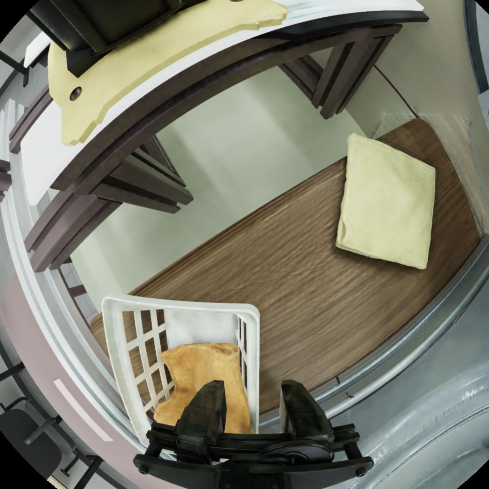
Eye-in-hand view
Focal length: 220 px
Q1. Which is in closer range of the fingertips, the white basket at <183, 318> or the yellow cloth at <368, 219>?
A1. The white basket

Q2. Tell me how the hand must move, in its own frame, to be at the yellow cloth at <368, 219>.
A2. 9.3cm to the right / 11.0cm up / 5.2cm forward

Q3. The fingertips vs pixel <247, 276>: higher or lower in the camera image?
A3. Lower

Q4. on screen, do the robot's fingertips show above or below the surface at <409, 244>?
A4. Below

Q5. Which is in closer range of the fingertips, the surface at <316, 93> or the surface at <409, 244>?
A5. The surface at <409, 244>

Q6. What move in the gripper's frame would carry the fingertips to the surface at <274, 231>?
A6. 1.5cm to the right / 10.0cm up / 6.1cm forward

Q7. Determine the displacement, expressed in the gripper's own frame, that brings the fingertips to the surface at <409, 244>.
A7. 13.8cm to the right / 8.8cm up / 5.3cm forward

